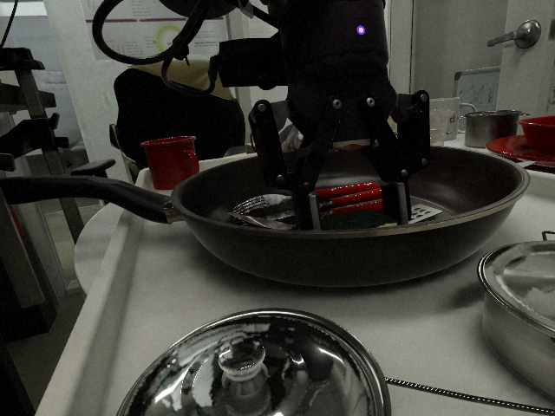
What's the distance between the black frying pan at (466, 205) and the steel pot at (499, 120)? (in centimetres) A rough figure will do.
42 cm
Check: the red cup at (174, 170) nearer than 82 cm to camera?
yes
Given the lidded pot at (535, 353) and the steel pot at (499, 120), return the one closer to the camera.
the lidded pot
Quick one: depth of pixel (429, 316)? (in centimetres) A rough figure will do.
19 cm
